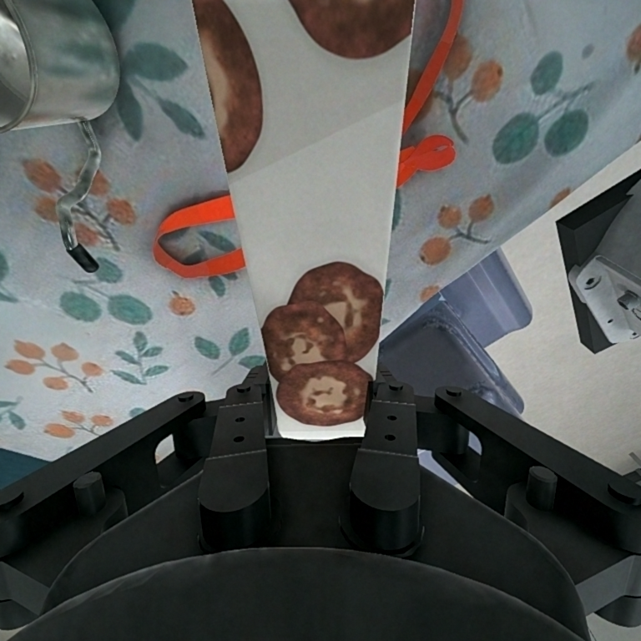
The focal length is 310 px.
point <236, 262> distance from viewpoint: 25.9 cm
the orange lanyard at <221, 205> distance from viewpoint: 23.1 cm
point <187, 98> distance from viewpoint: 19.6 cm
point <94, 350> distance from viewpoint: 30.1 cm
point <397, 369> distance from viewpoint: 52.6 cm
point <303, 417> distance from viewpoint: 13.3 cm
